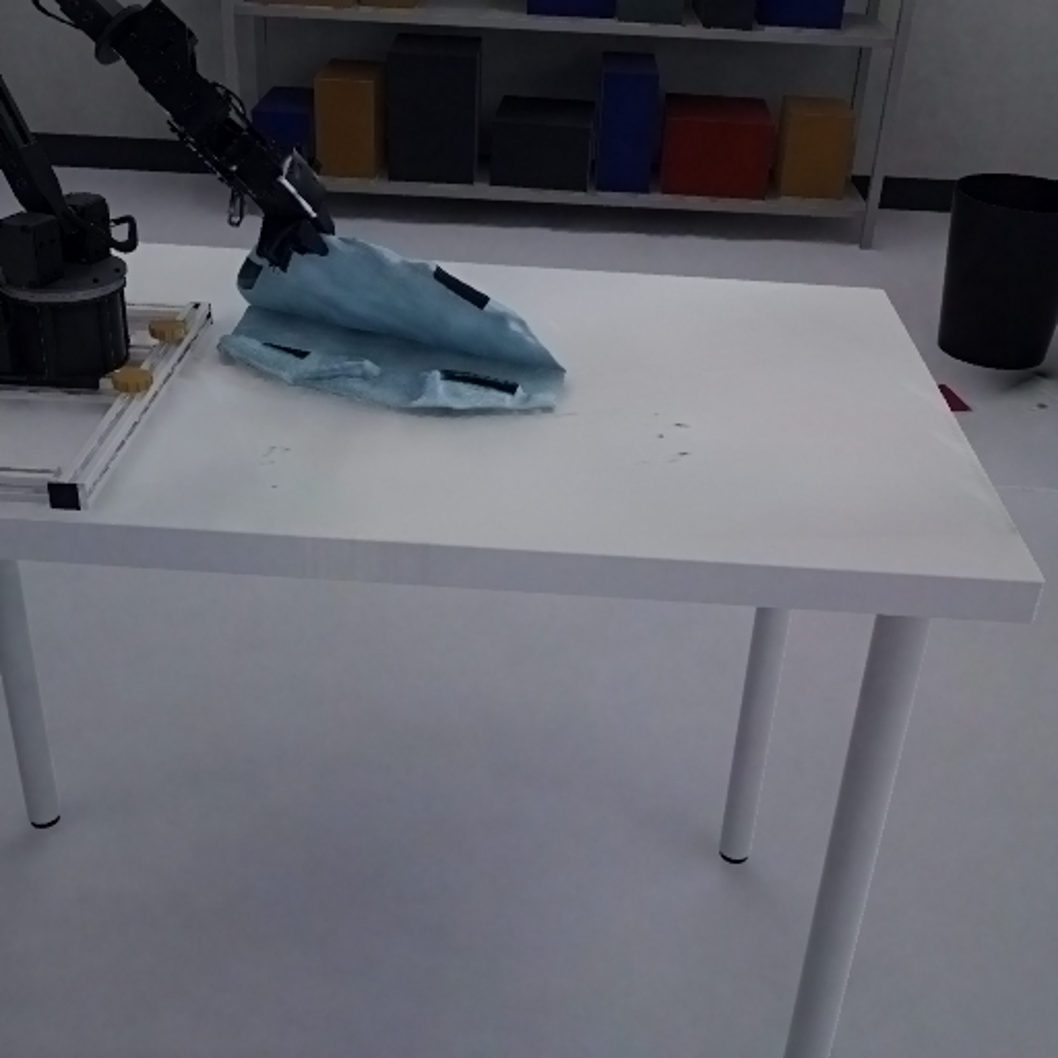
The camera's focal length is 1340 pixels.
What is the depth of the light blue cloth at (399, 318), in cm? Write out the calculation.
Real span ≈ 11.6 cm
Endpoints: (382, 404), (412, 260)
Span in pixels = √((412 - 382)² + (404 - 260)²) = 147 px
Depth = focal length · real span / span in pixels = 1340 · 11.6 / 147 = 105.7 cm
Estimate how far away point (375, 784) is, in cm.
176.4
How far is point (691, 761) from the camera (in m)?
1.833
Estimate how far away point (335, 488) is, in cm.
94.2
